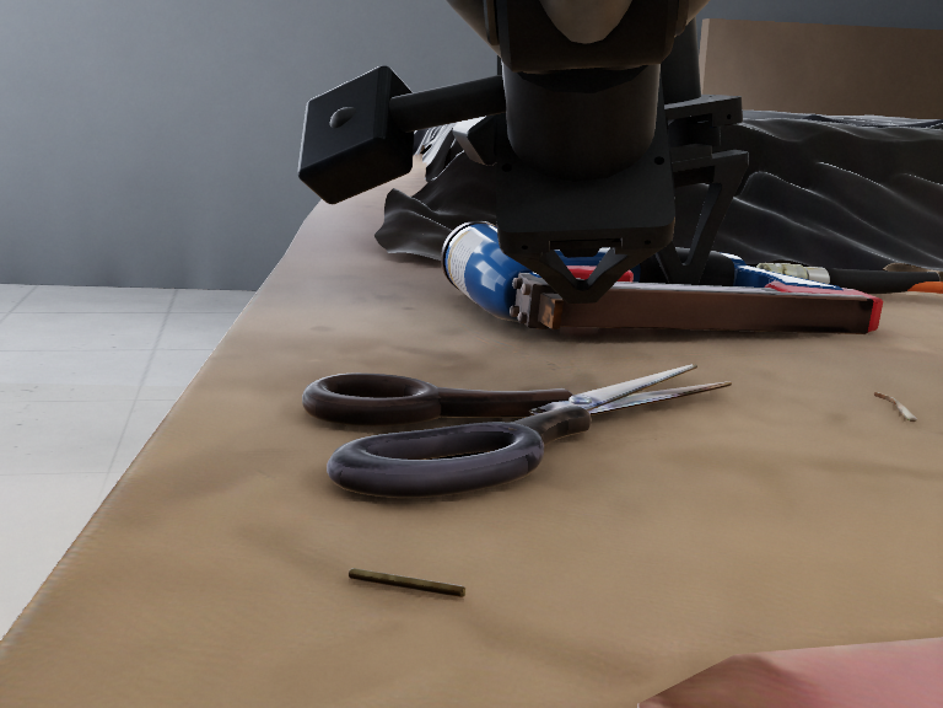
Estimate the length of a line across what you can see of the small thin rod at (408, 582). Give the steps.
Actual size ≈ 3.0 cm
Edges: (349, 572), (466, 592)
Size in the image = √((466 - 349)² + (592 - 572)²) = 119 px
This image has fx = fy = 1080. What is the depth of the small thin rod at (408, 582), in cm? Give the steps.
Depth = focal length · actual size / size in the image = 1080 · 3.0 / 119 = 27.2 cm
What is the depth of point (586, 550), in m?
0.295
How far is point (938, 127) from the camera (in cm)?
102.9
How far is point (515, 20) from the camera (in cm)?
30.1
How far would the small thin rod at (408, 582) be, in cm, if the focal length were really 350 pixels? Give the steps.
Depth = focal length · actual size / size in the image = 350 · 3.0 / 119 = 8.8 cm
